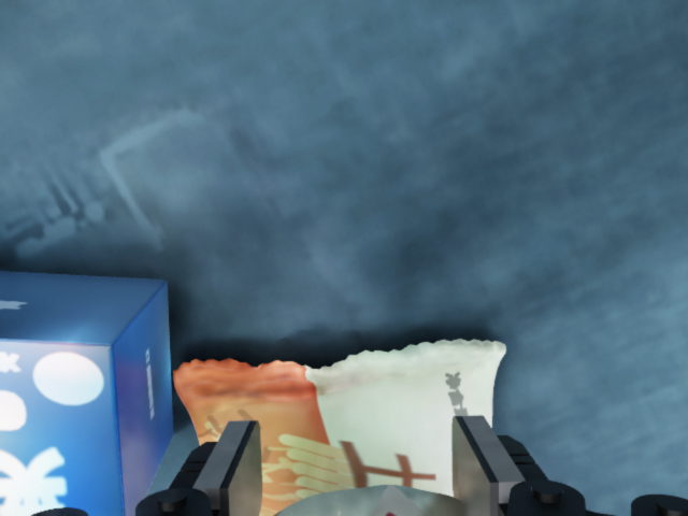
Q1. I need the actual distance from the spot at pixel (124, 171) to the spot at pixel (614, 271), not the on-screen one.
A1. Roughly 149mm.

Q2. Is it more than 87mm from the camera to the spot at pixel (411, 298)? (Y/N)
A2. Y.

Q3. how far away is the spot at pixel (124, 171) from the camera in this shot
A3. Roughly 181mm.

Q4. I want to know how far the spot at pixel (206, 124) is from the camera.
A4. Roughly 178mm.

Q5. What's farther from the viewpoint: the spot at pixel (620, 51) or the spot at pixel (502, 428)?
A5. The spot at pixel (502, 428).

Q6. Let me know whether the spot at pixel (258, 249) is farther from the camera than 300mm. (Y/N)
A6. N.

